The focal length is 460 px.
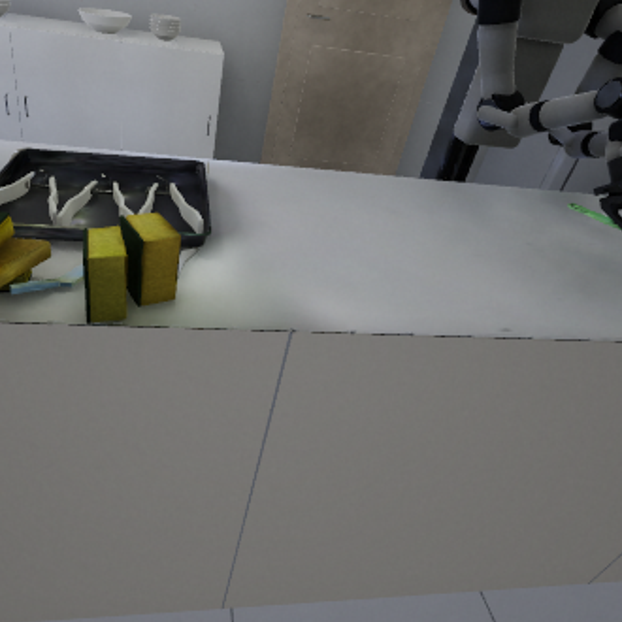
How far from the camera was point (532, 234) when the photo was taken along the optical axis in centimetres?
100.4

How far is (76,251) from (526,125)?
0.946 m

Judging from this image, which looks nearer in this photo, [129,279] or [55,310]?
[55,310]

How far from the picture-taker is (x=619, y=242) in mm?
1062

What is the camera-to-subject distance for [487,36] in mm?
1016

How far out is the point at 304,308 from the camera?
25.20 inches

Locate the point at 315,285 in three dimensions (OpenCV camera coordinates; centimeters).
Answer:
(0.5, -3.9, 68.9)

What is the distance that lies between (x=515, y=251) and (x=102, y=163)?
32.17 inches

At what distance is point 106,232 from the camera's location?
0.512 m

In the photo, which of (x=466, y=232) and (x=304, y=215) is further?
(x=466, y=232)

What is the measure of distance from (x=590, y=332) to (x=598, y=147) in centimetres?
64.8

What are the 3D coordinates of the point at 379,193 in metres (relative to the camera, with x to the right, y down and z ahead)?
(0.150, -0.263, 1.025)

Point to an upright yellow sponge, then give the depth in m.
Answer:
(149, 279), 0.545 m

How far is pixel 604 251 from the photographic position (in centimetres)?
100.5

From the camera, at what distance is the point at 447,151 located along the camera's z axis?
1.431 metres

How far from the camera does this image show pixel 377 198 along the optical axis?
0.997 metres

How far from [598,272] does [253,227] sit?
2.093 feet

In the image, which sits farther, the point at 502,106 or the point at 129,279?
the point at 502,106
